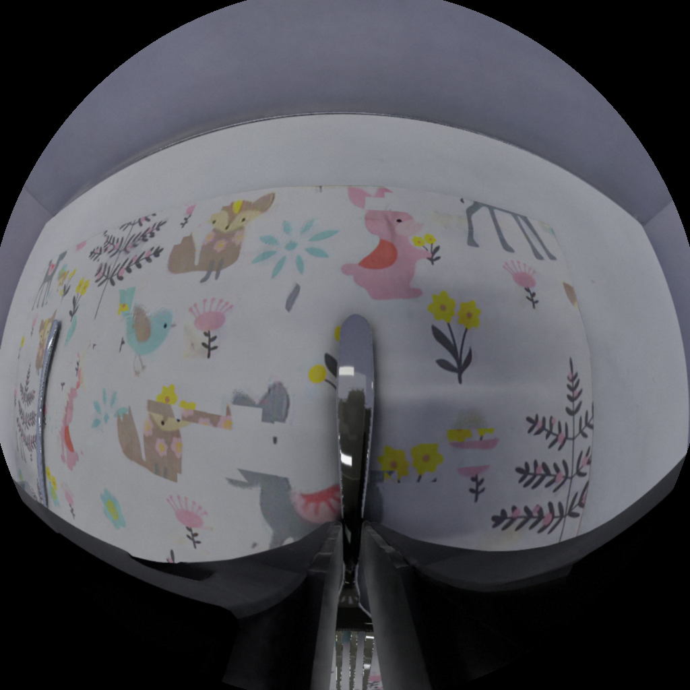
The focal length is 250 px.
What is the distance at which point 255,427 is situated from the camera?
0.306ft

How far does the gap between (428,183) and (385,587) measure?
18.8 cm

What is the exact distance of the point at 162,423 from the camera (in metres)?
0.093

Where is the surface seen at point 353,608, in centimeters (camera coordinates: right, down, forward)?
(0.4, 11.1, 6.1)

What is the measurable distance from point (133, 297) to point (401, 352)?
159mm

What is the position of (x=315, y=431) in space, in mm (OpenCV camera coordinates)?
(-12, 34, 93)

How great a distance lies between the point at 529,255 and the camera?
114 millimetres

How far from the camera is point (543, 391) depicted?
9.3 centimetres

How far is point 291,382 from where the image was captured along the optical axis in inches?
3.86

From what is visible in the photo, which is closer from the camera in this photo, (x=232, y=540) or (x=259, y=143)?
(x=232, y=540)

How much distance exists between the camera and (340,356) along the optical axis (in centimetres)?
9.4

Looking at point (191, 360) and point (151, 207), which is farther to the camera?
point (151, 207)

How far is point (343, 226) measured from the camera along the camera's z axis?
11.8cm

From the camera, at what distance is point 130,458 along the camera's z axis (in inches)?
3.45

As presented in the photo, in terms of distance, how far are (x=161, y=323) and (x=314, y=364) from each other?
88 mm

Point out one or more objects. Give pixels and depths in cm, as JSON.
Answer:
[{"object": "silver fork", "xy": [350, 383], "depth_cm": 8.9}]

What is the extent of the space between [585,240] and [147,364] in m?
0.321

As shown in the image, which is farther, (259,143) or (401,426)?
(259,143)
